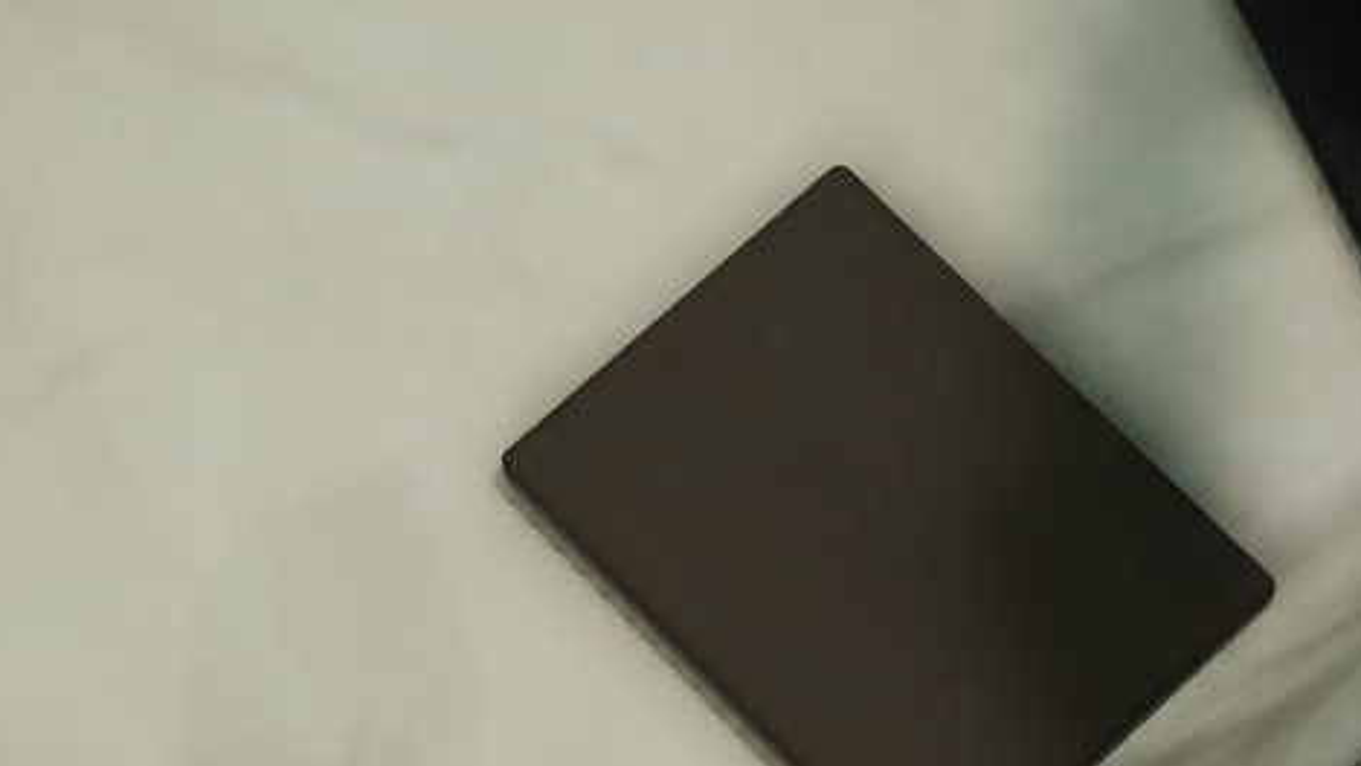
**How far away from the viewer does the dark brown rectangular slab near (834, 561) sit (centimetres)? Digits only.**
113

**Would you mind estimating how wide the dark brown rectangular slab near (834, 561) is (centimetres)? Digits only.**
20

